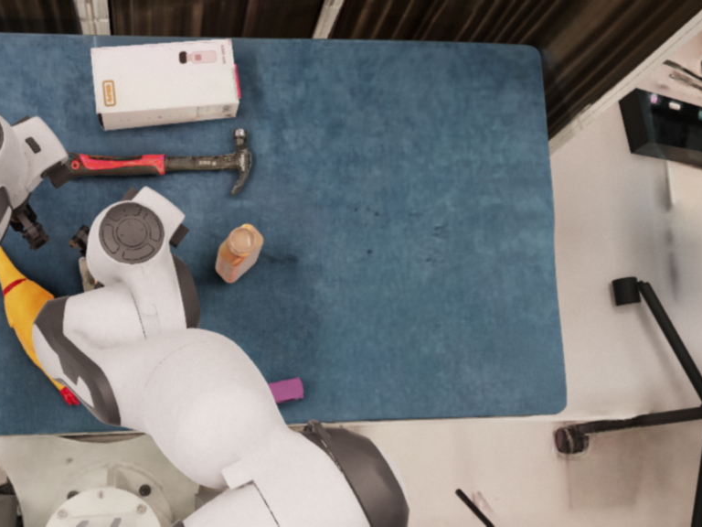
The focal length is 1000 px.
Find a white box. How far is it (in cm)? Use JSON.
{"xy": [118, 80], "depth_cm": 144.3}
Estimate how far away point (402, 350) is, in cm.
152.9
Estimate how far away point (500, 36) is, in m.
1.71
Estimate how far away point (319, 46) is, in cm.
159.5
